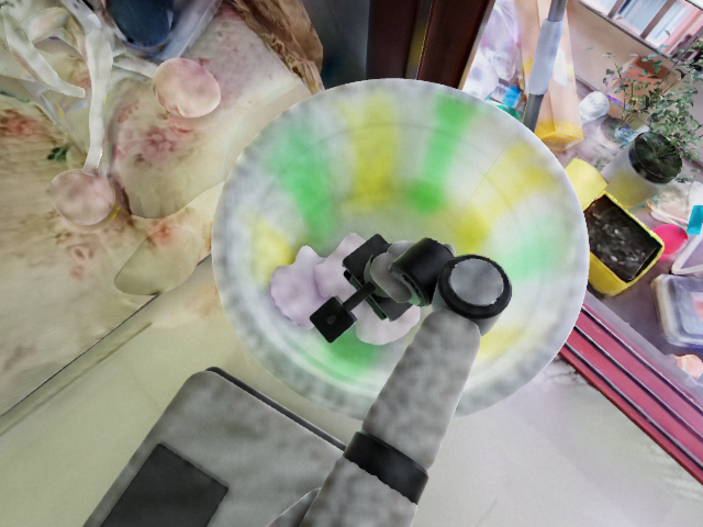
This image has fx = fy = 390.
I'm trying to tell which is farther from the camera, the green potted plant located at column 632, row 164 or the grey pole located at column 538, row 76.
The green potted plant.

Report the depth value at point column 298, row 362.
Roughly 44.5 cm.

camera to point column 55, row 197 distance pls
Roughly 55.1 cm.

